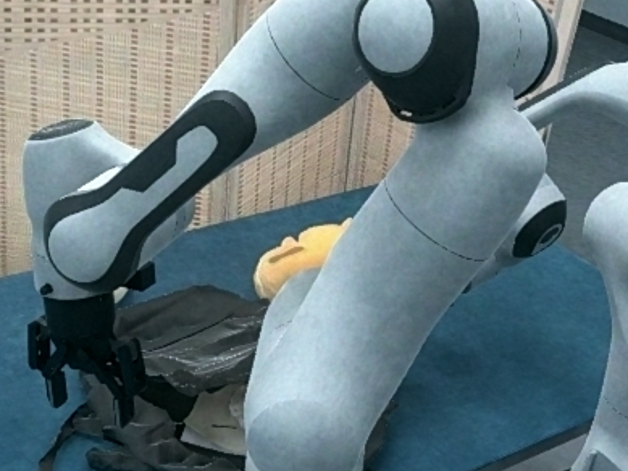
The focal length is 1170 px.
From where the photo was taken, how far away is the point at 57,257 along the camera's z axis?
1086mm

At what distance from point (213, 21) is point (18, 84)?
33.5 centimetres

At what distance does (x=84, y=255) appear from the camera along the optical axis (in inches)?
42.26

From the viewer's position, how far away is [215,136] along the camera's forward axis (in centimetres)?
101.8

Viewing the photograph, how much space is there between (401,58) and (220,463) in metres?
0.718

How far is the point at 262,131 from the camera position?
1.025 m

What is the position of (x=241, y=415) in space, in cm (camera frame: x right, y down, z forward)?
(-9.2, 22.7, 150.3)

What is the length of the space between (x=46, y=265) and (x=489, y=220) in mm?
500

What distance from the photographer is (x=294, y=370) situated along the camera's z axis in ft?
3.190

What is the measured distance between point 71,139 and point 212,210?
0.941 metres

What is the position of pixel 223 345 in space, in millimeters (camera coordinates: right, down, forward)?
(-126, 153, 1641)

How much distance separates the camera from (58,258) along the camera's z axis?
108.5cm

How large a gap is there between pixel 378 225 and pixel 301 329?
0.366ft

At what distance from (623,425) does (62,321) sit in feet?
2.152

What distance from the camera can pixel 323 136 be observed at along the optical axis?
2.396 metres

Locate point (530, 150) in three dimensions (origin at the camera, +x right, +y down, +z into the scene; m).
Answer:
(0.169, -0.067, 0.920)

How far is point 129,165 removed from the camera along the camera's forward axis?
1049mm

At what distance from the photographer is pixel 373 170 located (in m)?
2.477
